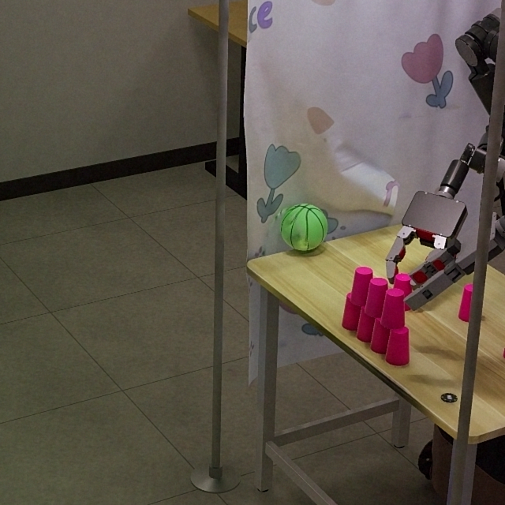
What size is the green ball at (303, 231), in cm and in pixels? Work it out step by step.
Physical span ≈ 12.8 cm
Opposite edges: (303, 203), (303, 250)
Apparent span = 250 - 203 = 47 px
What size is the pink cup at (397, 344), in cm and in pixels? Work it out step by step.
Physical span ≈ 9.1 cm
Opposite edges: (397, 329), (397, 365)
Apparent span = 365 - 329 = 36 px
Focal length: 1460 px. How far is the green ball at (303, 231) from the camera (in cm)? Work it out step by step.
Depth = focal length * physical span / apparent span = 1460 * 12.8 / 47 = 397.6 cm
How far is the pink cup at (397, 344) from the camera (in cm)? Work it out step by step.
Depth = focal length * physical span / apparent span = 1460 * 9.1 / 36 = 369.1 cm
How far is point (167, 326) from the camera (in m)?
5.161
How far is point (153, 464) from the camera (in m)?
4.395
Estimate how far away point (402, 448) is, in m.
4.506
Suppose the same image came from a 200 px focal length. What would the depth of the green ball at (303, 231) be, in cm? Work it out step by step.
Depth = focal length * physical span / apparent span = 200 * 12.8 / 47 = 54.5 cm
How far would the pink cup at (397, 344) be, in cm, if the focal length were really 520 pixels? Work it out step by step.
Depth = focal length * physical span / apparent span = 520 * 9.1 / 36 = 131.4 cm
